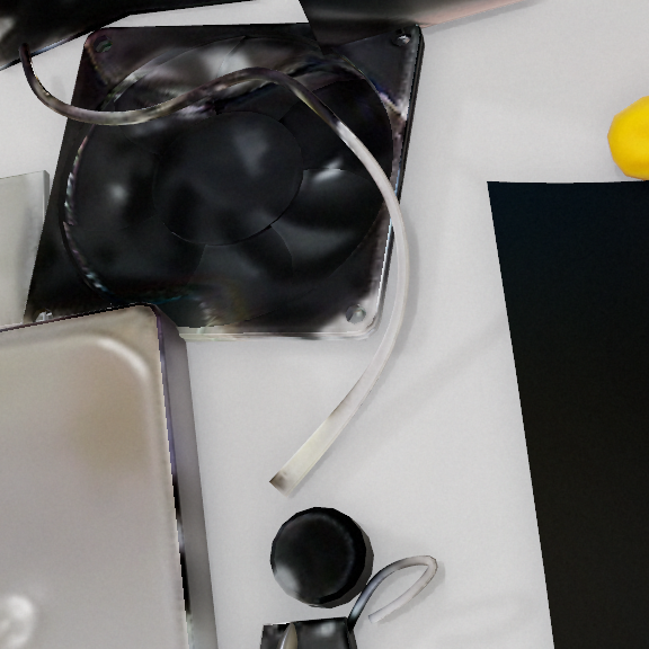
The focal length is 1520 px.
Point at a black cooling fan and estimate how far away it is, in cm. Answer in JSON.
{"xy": [230, 169], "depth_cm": 35.6}
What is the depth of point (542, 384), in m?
0.32
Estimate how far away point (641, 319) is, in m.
0.33
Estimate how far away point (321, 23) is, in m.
0.35
